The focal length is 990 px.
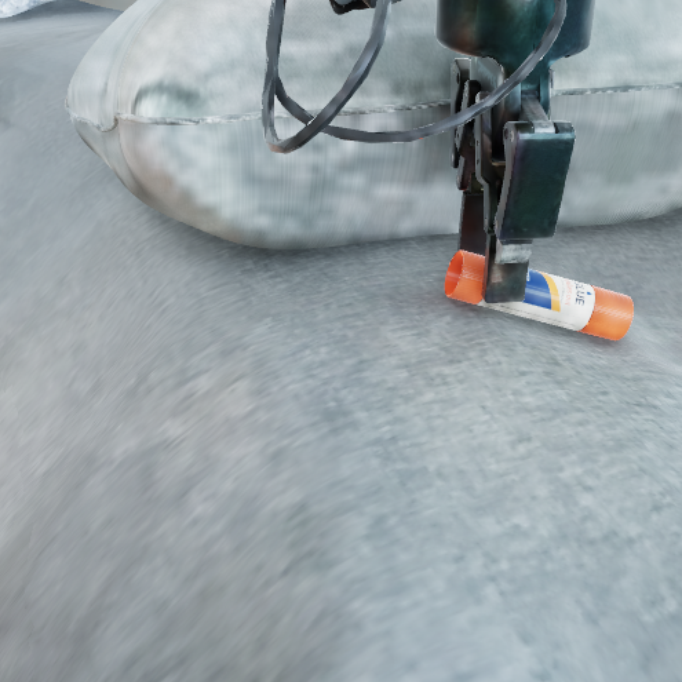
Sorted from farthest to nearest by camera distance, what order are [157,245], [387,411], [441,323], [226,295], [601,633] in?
[157,245] > [226,295] > [441,323] > [387,411] > [601,633]

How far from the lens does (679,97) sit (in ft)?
2.091

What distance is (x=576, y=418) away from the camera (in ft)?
1.497

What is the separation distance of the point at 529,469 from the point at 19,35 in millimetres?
1136

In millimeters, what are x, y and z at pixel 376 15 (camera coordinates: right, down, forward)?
(12, -112, 345)

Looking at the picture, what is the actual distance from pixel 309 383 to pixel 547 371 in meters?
0.119

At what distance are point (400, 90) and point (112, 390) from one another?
0.239 m

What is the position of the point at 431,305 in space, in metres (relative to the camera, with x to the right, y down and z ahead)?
(0.050, -0.020, 0.545)

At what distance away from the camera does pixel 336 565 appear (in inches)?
15.15

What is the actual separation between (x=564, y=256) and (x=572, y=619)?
0.338m

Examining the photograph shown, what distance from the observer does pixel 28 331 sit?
0.711m

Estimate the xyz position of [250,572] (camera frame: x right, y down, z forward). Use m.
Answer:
(-0.038, 0.096, 0.408)

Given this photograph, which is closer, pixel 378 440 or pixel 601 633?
pixel 601 633

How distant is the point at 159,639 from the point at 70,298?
0.343 m

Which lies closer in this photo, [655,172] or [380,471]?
[380,471]

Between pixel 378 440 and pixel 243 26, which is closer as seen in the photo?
pixel 378 440

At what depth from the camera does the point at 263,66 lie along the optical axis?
53.1 centimetres

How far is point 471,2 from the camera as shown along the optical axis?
45.0 centimetres

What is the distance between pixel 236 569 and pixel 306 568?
3.9 centimetres

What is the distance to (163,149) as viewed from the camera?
1.711ft

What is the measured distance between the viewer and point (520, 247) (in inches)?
19.25

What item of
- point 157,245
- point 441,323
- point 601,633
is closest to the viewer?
point 601,633

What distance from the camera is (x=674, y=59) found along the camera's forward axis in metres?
0.629
